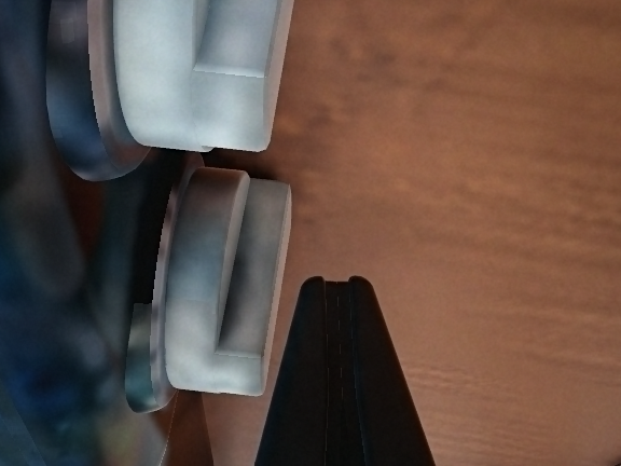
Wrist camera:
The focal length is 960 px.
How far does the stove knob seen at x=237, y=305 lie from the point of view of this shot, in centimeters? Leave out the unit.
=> 11.4
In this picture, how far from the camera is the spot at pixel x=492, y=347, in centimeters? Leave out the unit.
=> 16.3
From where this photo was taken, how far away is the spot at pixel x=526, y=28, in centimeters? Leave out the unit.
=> 10.4
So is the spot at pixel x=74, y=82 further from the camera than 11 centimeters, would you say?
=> Nope
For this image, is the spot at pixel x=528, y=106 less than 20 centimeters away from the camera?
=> Yep
